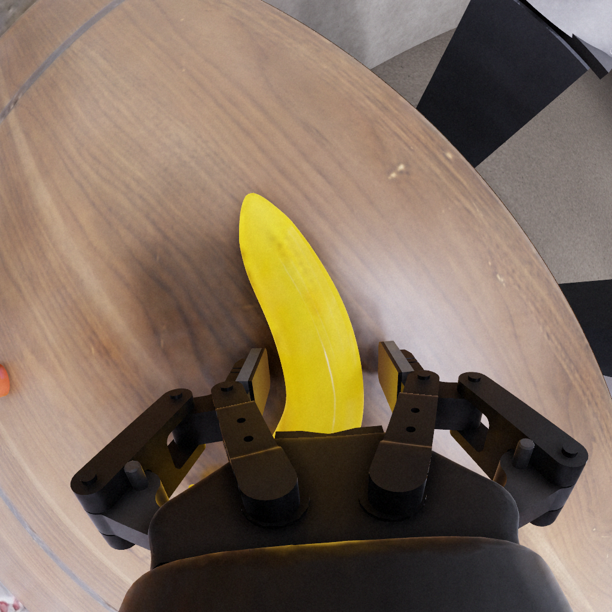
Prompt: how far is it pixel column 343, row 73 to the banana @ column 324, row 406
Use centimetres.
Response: 19 centimeters.

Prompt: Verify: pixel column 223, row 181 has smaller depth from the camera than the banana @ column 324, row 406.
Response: No.

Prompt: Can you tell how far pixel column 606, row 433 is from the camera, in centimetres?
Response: 16 centimeters.

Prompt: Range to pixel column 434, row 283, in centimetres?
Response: 16 centimeters.

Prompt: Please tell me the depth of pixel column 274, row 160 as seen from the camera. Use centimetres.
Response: 16 centimeters.

